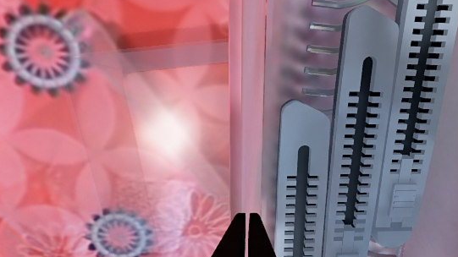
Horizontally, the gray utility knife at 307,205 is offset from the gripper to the right.
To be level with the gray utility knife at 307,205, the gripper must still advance 31 mm.
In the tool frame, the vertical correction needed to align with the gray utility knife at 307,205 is 19 mm down.
